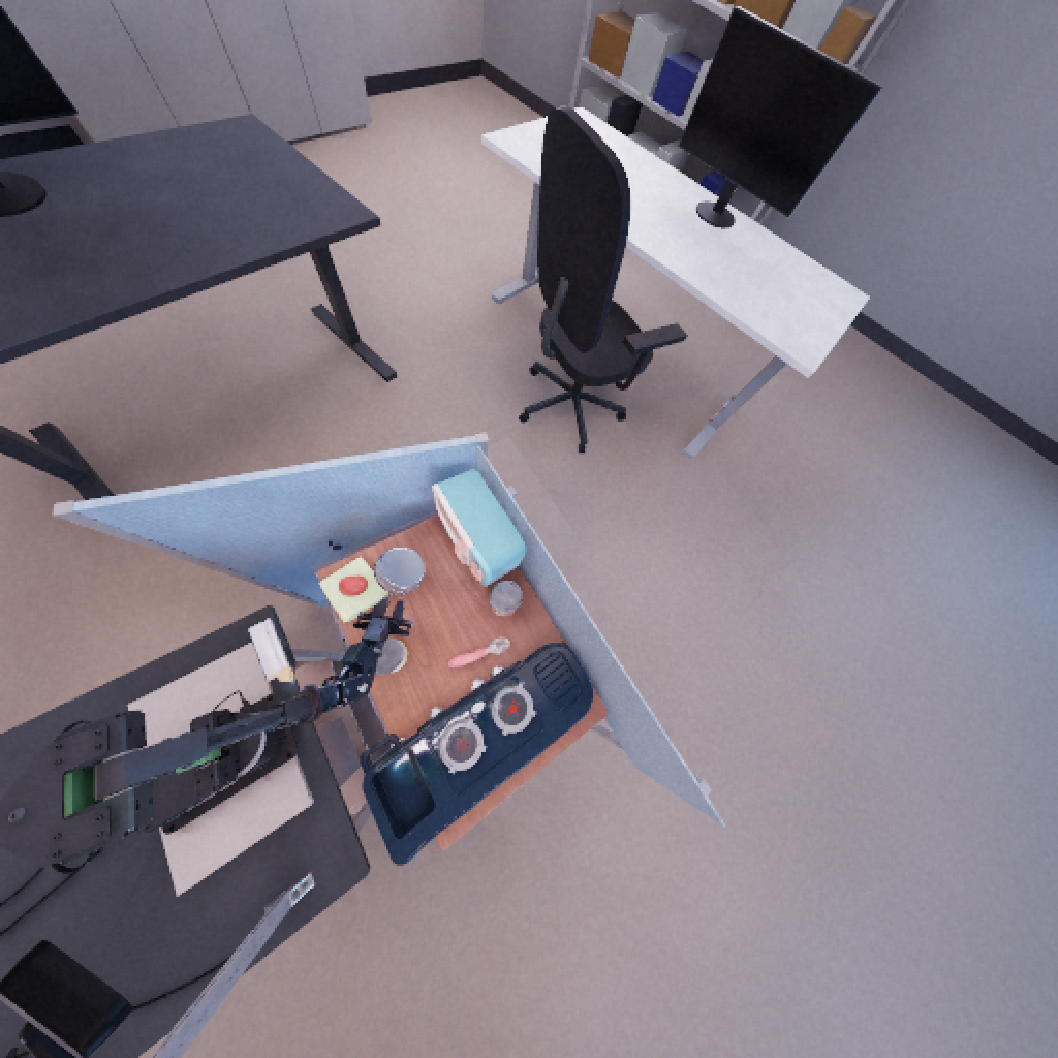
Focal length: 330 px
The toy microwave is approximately 232 mm in width.
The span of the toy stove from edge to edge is 167 mm.
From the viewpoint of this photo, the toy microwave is 682 mm away.
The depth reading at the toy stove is 594 mm.
